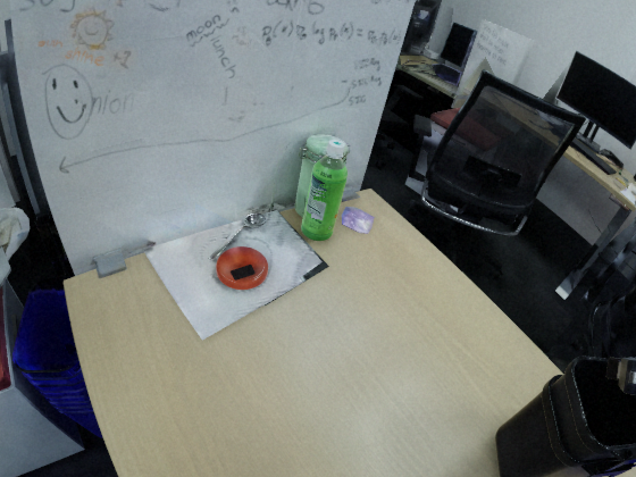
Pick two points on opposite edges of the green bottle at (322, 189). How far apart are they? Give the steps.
True span ≈ 6.4 cm
Edge pixels: (309, 186), (342, 194)
Apparent span = sqrt((342 - 309)^2 + (194 - 186)^2) = 34 px
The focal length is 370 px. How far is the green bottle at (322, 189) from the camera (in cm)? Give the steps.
Distance = focal length * true span / apparent span = 370 * 6.4 / 34 = 69.6 cm
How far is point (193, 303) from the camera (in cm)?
56.9
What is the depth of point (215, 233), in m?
0.693
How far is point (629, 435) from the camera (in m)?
0.388
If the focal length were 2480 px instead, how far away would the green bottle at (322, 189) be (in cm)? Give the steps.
Distance = focal length * true span / apparent span = 2480 * 6.4 / 34 = 466.8 cm
